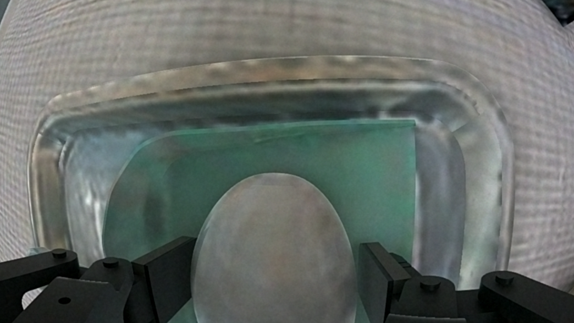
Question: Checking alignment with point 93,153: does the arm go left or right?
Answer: left

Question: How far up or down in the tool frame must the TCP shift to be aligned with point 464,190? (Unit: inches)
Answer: up: 1.1 inches

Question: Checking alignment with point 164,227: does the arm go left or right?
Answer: left

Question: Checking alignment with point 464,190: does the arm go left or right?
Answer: right

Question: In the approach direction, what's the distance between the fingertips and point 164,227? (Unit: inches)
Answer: 0.2 inches

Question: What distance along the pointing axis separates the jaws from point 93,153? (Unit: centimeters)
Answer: 0.7 centimeters

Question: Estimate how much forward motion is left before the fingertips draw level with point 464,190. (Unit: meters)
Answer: 0.007 meters

